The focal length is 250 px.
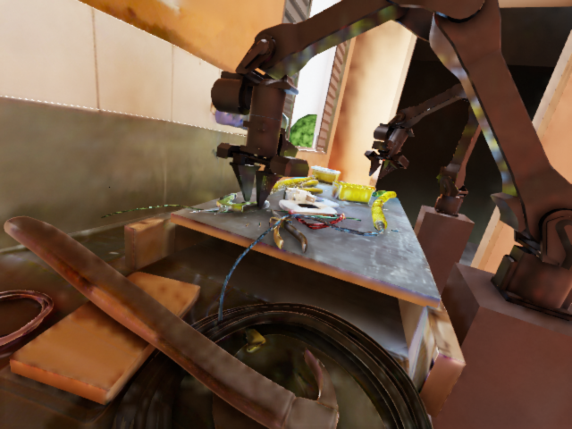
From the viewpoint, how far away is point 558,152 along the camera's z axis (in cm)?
146.6

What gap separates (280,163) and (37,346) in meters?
0.33

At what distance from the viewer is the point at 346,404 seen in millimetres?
227

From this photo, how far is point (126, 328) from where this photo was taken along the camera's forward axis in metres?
0.25

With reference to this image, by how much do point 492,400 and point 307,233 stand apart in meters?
0.31

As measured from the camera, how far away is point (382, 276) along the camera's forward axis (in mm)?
310

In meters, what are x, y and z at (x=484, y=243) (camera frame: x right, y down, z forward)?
(1.380, 0.202, 1.731)

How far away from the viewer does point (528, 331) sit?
27.2cm

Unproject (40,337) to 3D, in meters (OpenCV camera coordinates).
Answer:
(-0.221, 0.111, 0.225)

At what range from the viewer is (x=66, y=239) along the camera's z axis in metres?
0.32

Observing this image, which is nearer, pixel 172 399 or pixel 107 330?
pixel 172 399

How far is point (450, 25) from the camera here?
0.28 m

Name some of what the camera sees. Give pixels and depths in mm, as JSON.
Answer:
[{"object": "hammer", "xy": [136, 308], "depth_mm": 242}, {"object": "yellow junction box", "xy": [341, 190], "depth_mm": 717}, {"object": "white cover plate", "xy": [290, 205], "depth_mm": 523}]

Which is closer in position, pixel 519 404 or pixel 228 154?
pixel 519 404

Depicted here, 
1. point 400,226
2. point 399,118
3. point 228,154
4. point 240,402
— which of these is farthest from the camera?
point 399,118

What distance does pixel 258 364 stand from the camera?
0.25 meters

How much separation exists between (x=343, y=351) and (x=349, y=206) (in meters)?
0.45

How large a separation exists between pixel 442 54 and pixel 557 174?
0.643 ft
